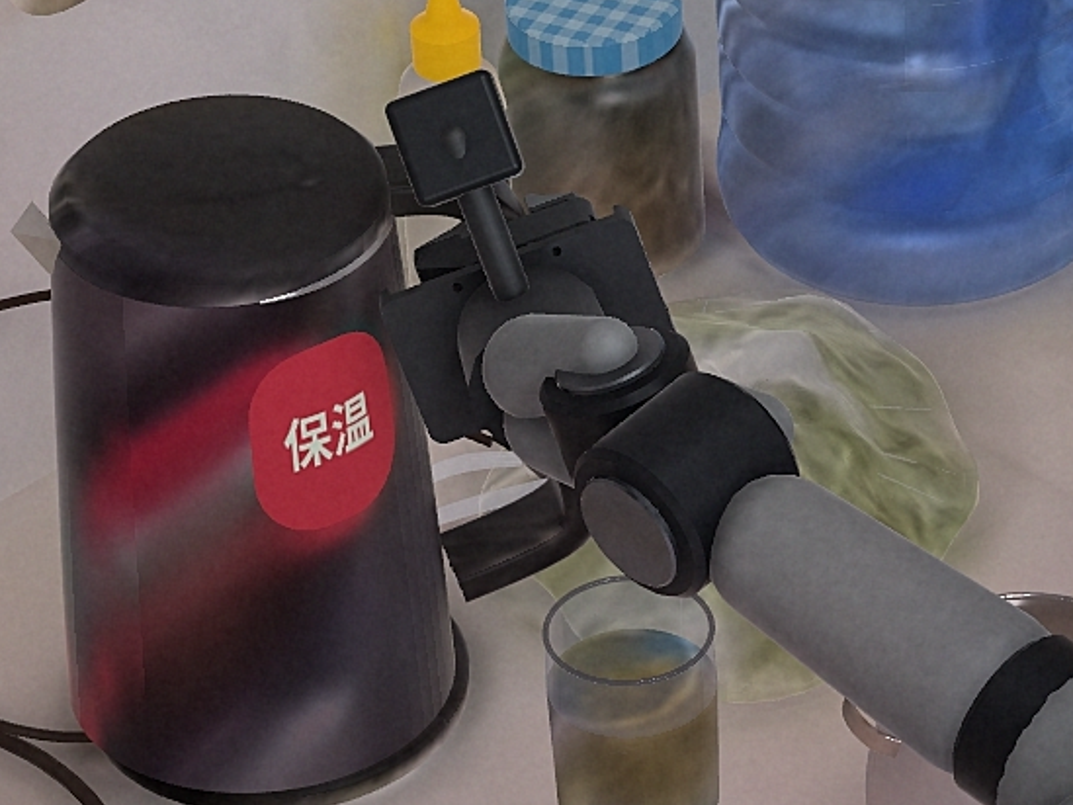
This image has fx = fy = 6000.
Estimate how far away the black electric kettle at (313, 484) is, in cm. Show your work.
Real size ≈ 27.1 cm
Edges: (264, 95), (350, 773)
Size in the image = √((350 − 264)² + (773 − 95)²) = 683 px
Depth = focal length × real size ÷ size in the image = 6000 × 27.1 ÷ 683 = 238.1 cm
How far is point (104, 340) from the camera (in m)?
2.288
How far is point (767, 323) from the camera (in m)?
2.567
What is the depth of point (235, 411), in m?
2.283
